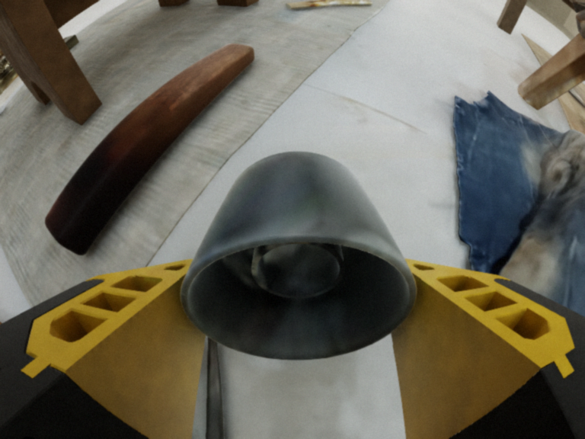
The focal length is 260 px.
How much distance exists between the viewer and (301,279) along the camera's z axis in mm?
86

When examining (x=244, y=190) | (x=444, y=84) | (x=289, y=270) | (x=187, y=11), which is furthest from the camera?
(x=187, y=11)

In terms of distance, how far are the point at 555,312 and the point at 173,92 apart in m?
0.233

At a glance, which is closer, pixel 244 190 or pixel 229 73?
pixel 244 190

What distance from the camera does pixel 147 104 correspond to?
0.163 meters

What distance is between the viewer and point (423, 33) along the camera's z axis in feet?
0.953

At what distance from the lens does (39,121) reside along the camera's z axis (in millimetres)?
224

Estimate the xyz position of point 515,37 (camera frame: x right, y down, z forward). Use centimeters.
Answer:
(59.3, -48.3, 37.8)

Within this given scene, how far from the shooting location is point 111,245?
0.153m

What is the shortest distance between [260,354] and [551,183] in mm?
297

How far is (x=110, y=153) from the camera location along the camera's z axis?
5.57 inches

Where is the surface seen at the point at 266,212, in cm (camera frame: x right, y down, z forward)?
(-0.5, -0.1, 4.9)

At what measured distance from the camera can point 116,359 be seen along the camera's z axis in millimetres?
32

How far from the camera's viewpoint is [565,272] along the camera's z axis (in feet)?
0.311

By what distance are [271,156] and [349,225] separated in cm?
4.0

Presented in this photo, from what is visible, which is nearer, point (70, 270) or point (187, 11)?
point (70, 270)

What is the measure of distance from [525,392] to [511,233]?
0.627 feet

